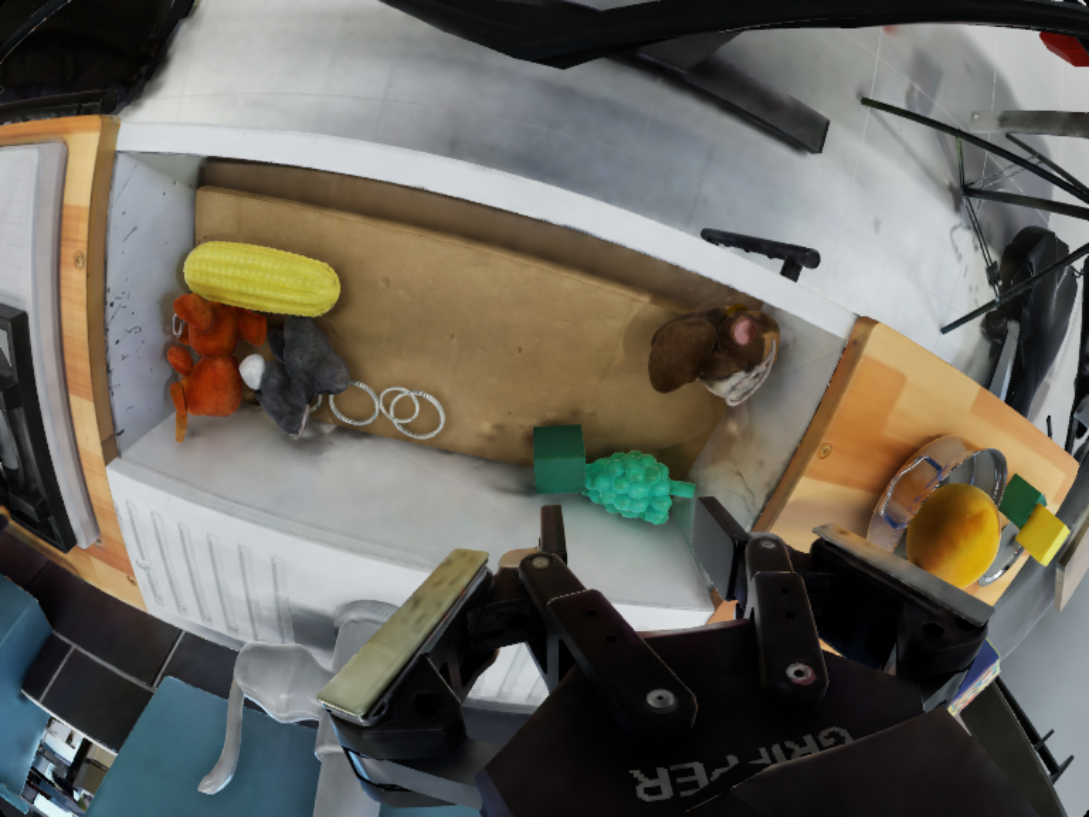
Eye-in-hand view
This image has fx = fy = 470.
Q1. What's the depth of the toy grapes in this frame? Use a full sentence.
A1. In this image, the depth of the toy grapes is roughly 260 millimeters.

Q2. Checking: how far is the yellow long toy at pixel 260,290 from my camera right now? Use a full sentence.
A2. From the viewpoint of this photo, the yellow long toy at pixel 260,290 is 188 millimeters away.

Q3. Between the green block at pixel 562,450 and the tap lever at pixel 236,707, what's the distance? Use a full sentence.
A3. The actual distance between the green block at pixel 562,450 and the tap lever at pixel 236,707 is close to 211 millimeters.

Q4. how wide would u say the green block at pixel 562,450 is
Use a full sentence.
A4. The green block at pixel 562,450 is approximately 29 millimeters in width.

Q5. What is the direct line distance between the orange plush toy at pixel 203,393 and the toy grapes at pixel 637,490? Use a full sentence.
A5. The distance separating the orange plush toy at pixel 203,393 and the toy grapes at pixel 637,490 is roughly 246 millimeters.

